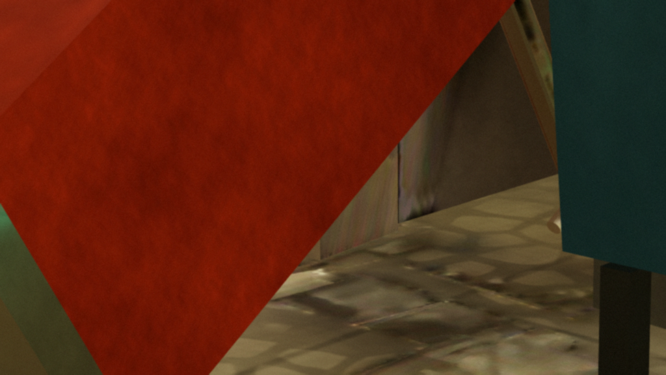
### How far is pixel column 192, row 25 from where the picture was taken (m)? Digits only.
2.37

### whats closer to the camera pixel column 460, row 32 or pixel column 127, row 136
pixel column 127, row 136

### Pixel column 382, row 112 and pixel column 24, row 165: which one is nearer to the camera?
pixel column 24, row 165

